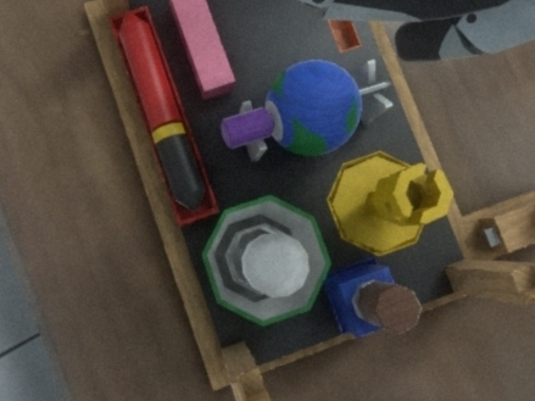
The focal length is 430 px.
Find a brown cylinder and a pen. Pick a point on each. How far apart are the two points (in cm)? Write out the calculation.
Brown cylinder: at (389, 307), depth ≈ 19.0 cm
Pen: at (161, 101), depth ≈ 22.2 cm
Difference across the image ≈ 14.2 cm
Depth difference = 22.2 − 19.0 = 3.2 cm
Distance = √(difference across the image² + depth difference²) = √(14.2² + 3.2²) = 14.6 cm
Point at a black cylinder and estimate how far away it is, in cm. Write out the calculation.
Location: (177, 161)
Opposite edges: (165, 125), (196, 210)
Span in pixels = √((196 − 165)² + (210 − 125)²) = 90 px
Actual span ≈ 4.6 cm
Depth = focal length × actual span / span in pixels = 430 × 4.6 / 90 = 22.0 cm
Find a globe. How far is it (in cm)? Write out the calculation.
Location: (305, 90)
Opposite edges: (301, 62), (326, 153)
Span in pixels = √((326 − 301)² + (153 − 62)²) = 94 px
Actual span ≈ 4.6 cm
Depth = focal length × actual span / span in pixels = 430 × 4.6 / 94 = 21.0 cm
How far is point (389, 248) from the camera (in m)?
0.24
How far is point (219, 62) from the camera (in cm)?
23.5
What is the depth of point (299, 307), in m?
0.21
